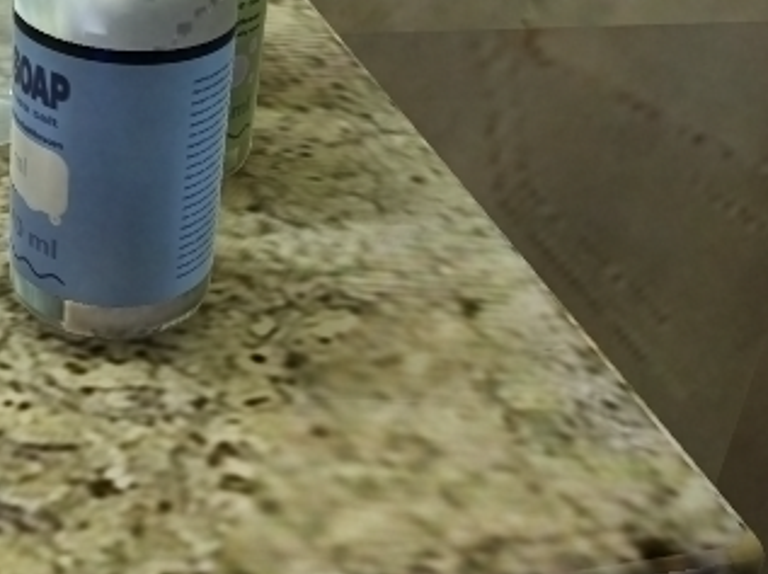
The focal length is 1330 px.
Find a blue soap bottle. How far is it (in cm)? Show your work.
Pixel: (132, 115)
Edges: (12, 117), (224, 133)
Span in the image = sqrt((224 - 12)**2 + (133 - 117)**2) = 213 px
Physical span ~ 6.4 cm
Depth = focal length * physical span / span in the image = 1330 * 6.4 / 213 = 40.0 cm
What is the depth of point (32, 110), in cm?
39.1
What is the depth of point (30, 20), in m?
0.380
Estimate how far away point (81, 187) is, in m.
0.392
